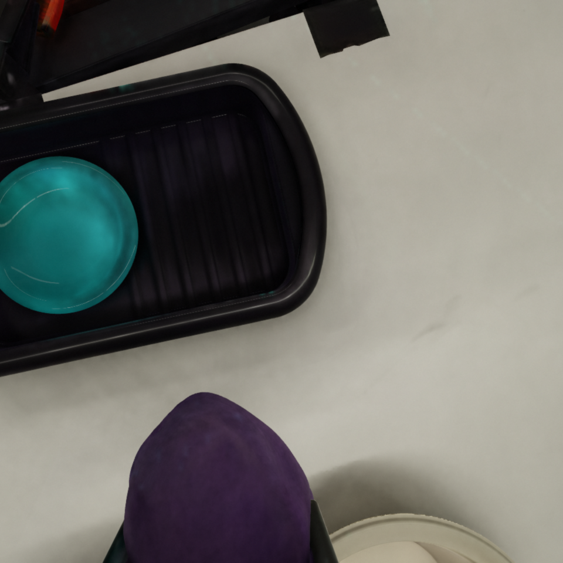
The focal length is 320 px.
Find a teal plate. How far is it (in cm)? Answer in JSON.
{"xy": [49, 207], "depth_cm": 21.0}
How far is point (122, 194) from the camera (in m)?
0.20
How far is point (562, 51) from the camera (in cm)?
21.7
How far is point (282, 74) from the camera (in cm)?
21.7
